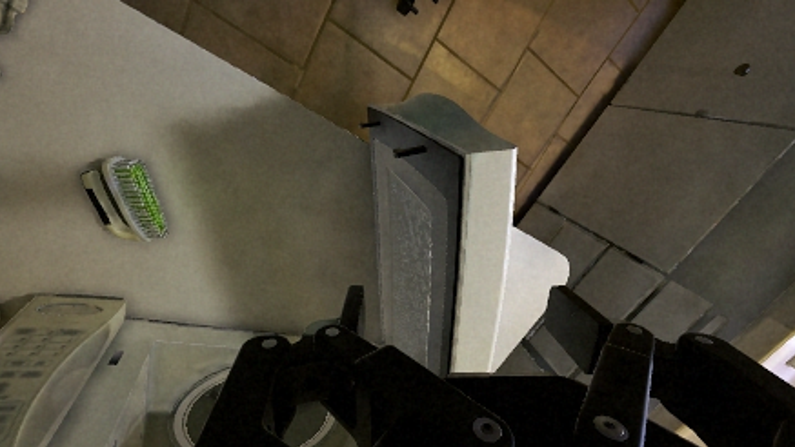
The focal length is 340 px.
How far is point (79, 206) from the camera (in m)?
0.42
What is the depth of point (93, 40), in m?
0.35
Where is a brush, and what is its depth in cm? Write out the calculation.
Location: (151, 222)
Endpoints: (108, 160), (141, 241)
Size in pixels = sqrt((141 - 108)**2 + (241 - 160)**2) = 87 px
Real size ~ 10.1 cm
Distance = focal length * real size / size in pixels = 340 * 10.1 / 87 = 39.5 cm
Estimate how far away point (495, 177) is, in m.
0.21
